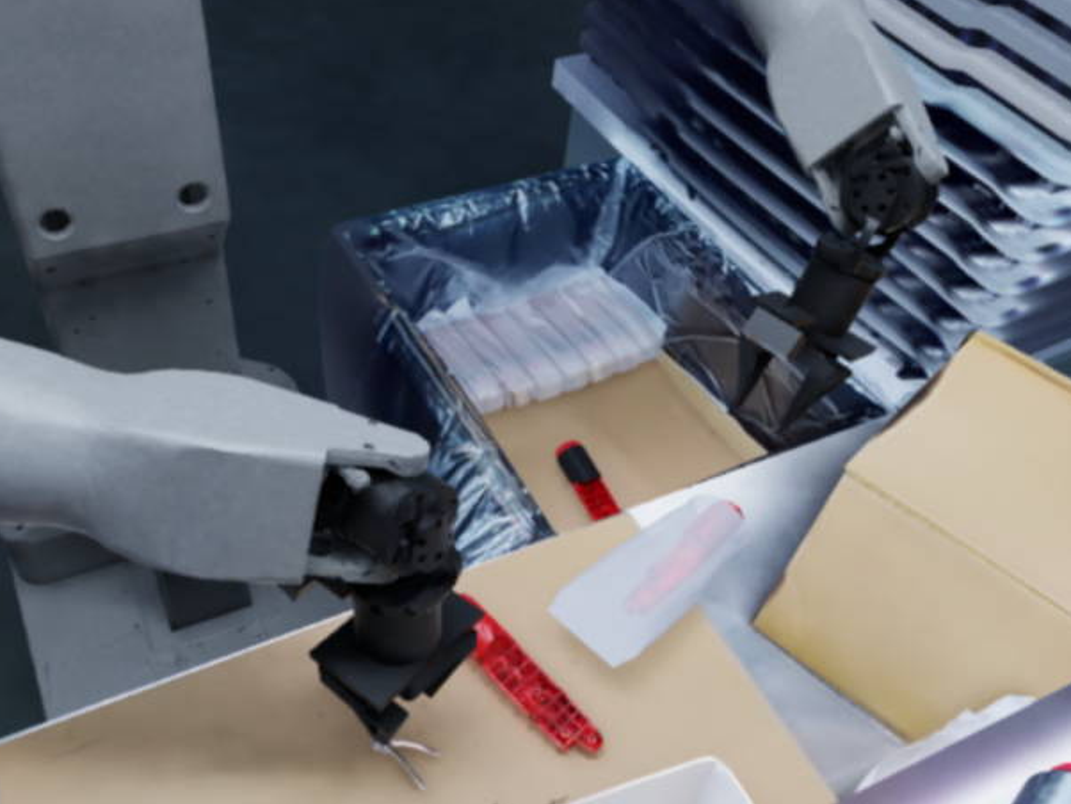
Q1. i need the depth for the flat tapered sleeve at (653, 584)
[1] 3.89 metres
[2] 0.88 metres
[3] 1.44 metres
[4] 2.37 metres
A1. [2]

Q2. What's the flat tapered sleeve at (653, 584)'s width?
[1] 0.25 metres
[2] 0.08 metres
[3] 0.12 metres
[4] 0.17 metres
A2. [2]

